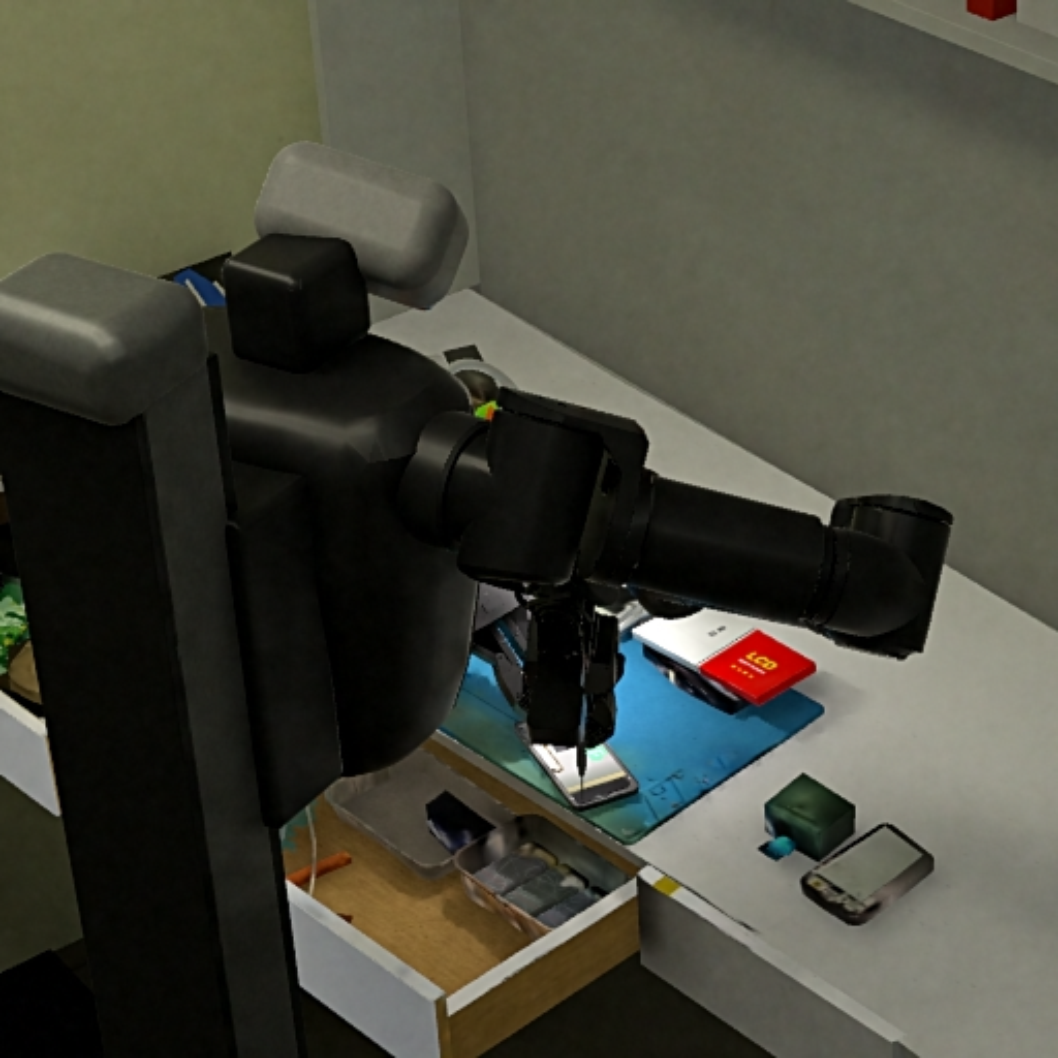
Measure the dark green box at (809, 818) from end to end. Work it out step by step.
Actual size ≈ 7.7 cm
Edge pixels: (773, 795), (844, 840)
Size in the image = √((844 − 773)² + (840 − 795)²) = 84 px
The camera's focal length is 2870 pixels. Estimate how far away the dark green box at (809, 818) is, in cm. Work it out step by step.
Depth = focal length × actual size ÷ size in the image = 2870 × 7.7 ÷ 84 = 263.1 cm
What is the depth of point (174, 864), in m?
2.19
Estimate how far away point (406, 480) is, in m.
2.13
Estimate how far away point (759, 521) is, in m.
2.13
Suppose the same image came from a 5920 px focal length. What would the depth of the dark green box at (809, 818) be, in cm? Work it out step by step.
Depth = focal length × actual size ÷ size in the image = 5920 × 7.7 ÷ 84 = 542.7 cm
